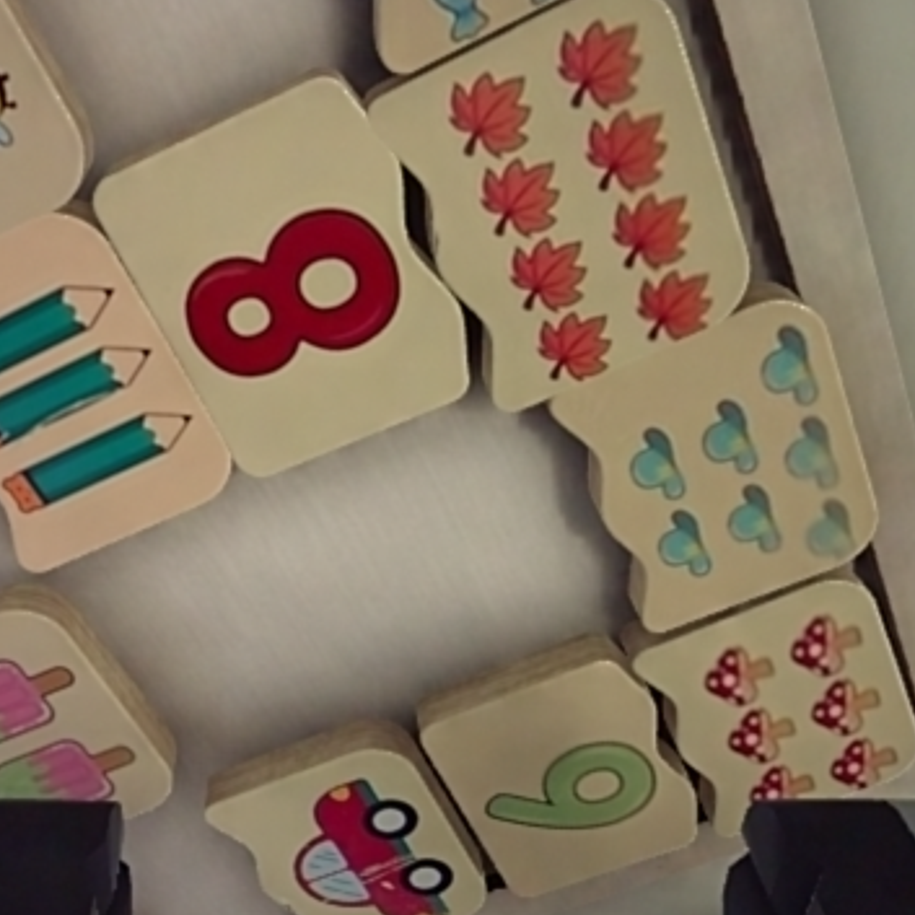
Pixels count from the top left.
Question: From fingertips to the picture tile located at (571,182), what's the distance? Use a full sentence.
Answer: Measured at the fingertips, my distance to the picture tile located at (571,182) is 6.0 centimetres.

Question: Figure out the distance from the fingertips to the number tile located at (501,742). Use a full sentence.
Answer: The number tile located at (501,742) sits 4.5 centimetres from the gripper's fingertips.

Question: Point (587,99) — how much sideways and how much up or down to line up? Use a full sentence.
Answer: Pointing the fingers straight at point (587,99) calls for a shift of 1.5 centimetres to the right and 5.3 centimetres up.

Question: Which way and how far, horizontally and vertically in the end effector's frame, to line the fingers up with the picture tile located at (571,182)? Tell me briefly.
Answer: Shift 1.5 centimetres to the right and 4.5 centimetres up.

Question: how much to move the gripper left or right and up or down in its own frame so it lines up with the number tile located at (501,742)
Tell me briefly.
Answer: Go 1.4 centimetres to the right and 2.5 centimetres down.

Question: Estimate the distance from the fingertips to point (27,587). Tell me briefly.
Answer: Point (27,587) lies roughly 5.9 centimetres from the fingertips.

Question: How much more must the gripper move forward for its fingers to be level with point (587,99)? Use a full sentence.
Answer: To be level with point (587,99), the gripper must still advance 3.7 centimetres.

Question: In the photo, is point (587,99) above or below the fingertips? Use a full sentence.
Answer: Point (587,99) appears above the fingertips in the photo.

